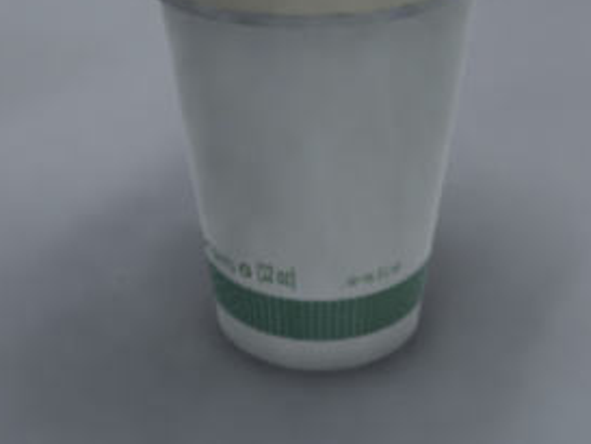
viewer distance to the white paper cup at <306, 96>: 28.2 centimeters
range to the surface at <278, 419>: 31.7 centimeters
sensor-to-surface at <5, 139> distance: 45.7 centimeters
